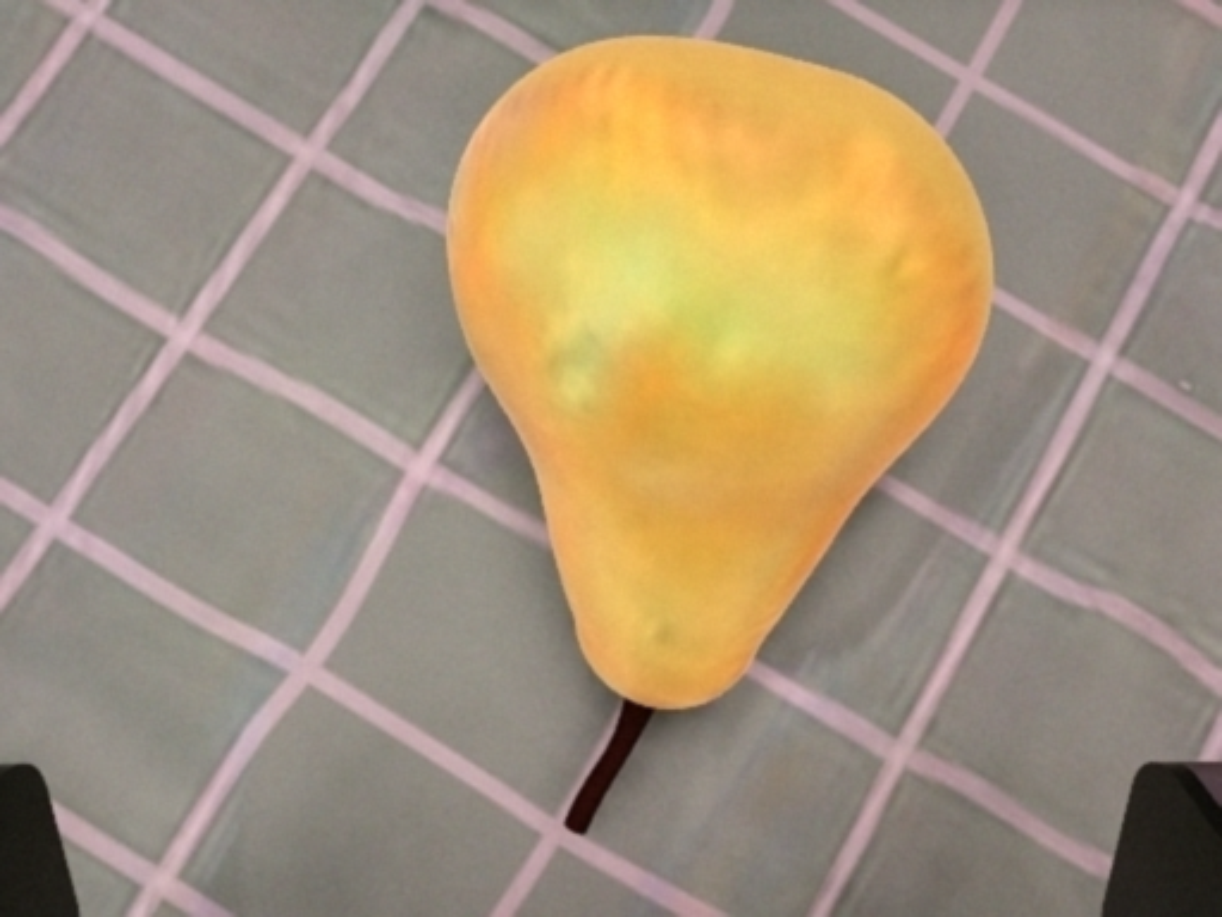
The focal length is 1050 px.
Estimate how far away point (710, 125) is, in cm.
12.0
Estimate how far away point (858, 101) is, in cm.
12.7
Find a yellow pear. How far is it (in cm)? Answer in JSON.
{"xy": [762, 330], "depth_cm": 11.6}
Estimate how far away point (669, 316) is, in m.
0.12
